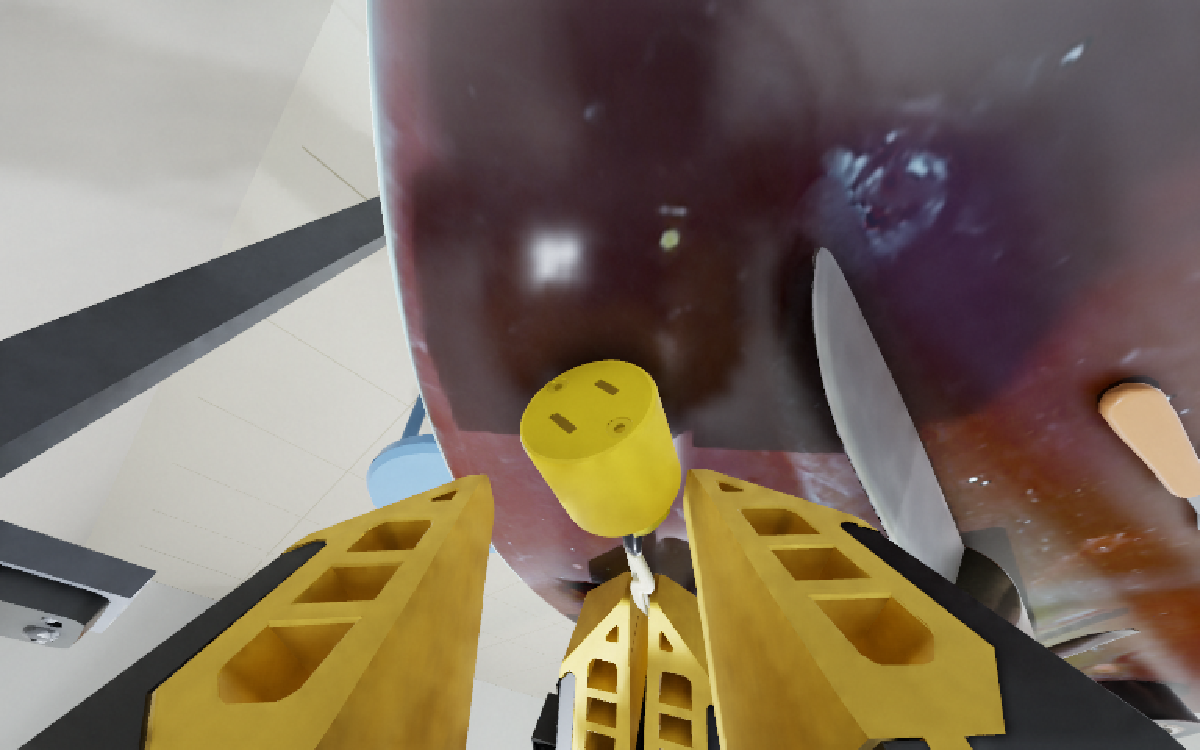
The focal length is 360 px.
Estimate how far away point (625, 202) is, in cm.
6.9
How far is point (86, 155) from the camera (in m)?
0.378
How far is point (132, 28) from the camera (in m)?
0.329
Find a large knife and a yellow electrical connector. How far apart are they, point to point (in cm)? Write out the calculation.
Large knife: pixel (902, 480), depth ≈ 9.1 cm
Yellow electrical connector: pixel (580, 432), depth ≈ 7.2 cm
Difference across the image ≈ 8.2 cm
Depth difference = 9.1 - 7.2 = 1.9 cm
Straight-line distance = sqrt(difference across the image^2 + depth difference^2) = sqrt(8.2^2 + 1.9^2) = 8.4 cm
